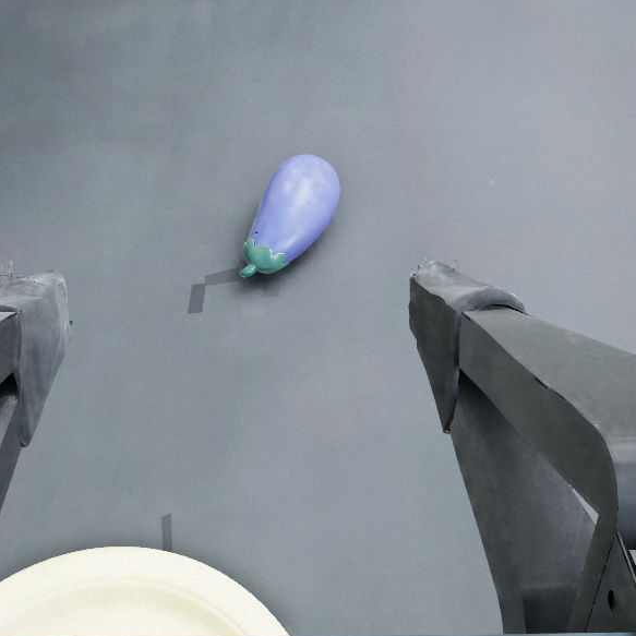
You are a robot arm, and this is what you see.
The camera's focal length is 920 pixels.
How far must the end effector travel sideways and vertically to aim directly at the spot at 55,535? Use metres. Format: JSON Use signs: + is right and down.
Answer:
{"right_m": -0.088, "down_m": 0.231}
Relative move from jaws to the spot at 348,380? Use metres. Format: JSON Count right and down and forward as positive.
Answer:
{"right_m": 0.047, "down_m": 0.197, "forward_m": 0.206}
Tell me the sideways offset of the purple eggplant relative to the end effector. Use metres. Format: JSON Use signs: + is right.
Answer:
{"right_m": 0.028}
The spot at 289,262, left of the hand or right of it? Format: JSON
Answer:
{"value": "right"}
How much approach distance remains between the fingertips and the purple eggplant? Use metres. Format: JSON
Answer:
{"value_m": 0.278}
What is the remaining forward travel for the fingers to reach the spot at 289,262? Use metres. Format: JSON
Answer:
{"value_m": 0.276}
